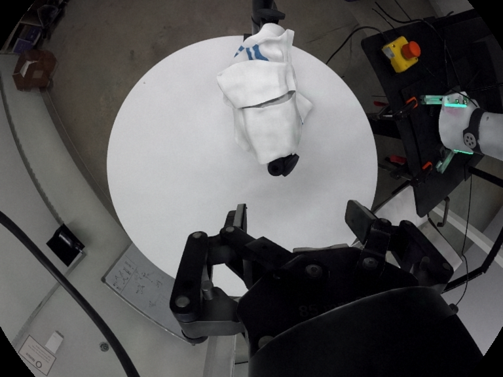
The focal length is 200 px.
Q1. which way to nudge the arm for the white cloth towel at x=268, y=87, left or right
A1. left

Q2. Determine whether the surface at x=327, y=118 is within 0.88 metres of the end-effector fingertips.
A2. yes

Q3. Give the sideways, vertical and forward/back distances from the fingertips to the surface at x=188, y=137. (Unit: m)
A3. left 0.217 metres, up 0.028 metres, forward 0.365 metres

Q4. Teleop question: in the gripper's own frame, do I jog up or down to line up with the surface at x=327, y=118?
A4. up

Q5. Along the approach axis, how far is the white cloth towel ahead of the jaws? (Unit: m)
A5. 0.093 metres

